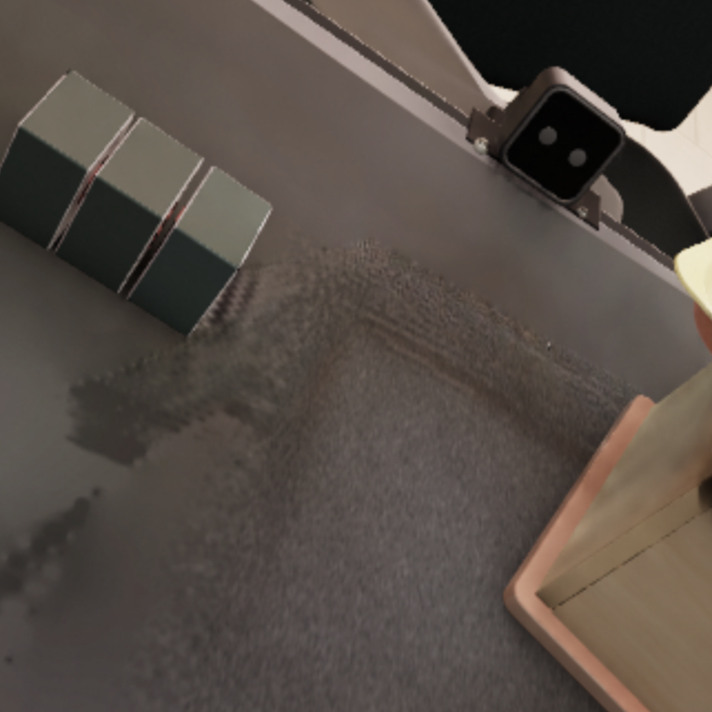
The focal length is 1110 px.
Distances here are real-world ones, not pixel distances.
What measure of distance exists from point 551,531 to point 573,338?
0.120m

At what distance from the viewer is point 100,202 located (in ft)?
1.110

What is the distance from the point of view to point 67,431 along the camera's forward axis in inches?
12.65

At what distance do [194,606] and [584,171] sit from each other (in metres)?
0.309

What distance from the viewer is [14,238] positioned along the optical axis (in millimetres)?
352

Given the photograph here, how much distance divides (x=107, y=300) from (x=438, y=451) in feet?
0.412

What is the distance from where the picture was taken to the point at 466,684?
343mm

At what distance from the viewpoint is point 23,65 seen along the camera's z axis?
400 millimetres

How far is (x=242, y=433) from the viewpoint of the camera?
355 millimetres

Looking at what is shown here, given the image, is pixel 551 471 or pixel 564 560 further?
pixel 551 471

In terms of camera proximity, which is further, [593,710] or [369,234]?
[369,234]

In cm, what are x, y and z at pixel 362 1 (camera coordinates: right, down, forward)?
(0.5, -22.8, 74.1)

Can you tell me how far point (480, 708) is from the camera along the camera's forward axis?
34.0 centimetres

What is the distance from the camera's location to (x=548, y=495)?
41.7 centimetres

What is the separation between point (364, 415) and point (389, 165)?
142 millimetres

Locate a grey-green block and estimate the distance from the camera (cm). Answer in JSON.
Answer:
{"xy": [87, 242], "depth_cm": 35.0}

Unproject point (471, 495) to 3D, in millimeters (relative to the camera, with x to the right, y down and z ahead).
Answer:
(41, 50, 394)

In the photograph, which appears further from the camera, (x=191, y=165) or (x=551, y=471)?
(x=551, y=471)
